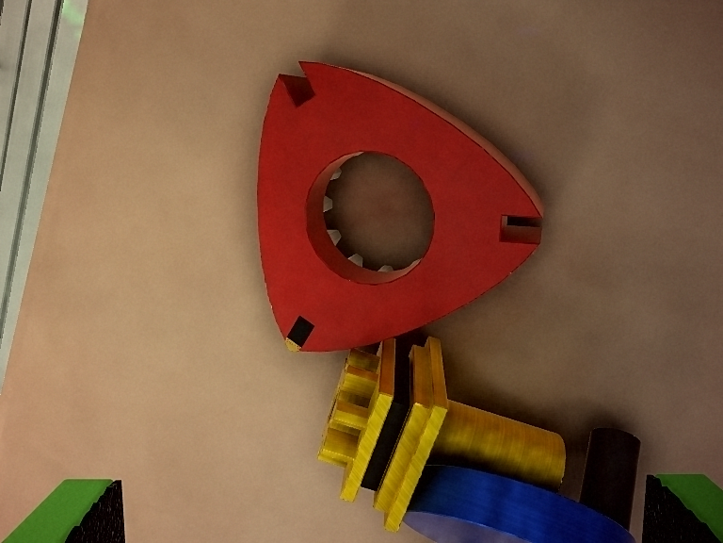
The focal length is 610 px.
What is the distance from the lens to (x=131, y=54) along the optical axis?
0.668 feet

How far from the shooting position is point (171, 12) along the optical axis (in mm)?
196

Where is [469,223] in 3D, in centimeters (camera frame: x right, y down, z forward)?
(2.8, -1.2, 15.9)

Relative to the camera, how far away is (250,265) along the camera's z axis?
0.688 feet

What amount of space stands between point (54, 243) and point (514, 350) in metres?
0.17

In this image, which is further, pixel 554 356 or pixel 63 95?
pixel 63 95

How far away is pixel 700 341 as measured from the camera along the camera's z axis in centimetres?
17.3

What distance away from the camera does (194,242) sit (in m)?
0.21

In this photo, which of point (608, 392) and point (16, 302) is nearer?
point (608, 392)

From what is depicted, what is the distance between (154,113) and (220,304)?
6.9 centimetres

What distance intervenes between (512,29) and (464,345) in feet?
0.31

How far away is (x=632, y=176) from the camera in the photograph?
6.61 inches

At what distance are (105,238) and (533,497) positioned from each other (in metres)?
0.17

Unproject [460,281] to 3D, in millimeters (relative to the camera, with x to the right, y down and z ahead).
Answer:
(27, 3, 164)

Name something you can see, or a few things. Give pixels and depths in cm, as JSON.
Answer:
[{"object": "rotor", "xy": [415, 128], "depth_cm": 15.8}, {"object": "gear", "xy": [379, 417], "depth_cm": 16.1}]

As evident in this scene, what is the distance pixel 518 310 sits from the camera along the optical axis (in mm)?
186

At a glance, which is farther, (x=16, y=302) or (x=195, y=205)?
(x=16, y=302)

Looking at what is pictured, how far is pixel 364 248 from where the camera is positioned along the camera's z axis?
7.72 inches
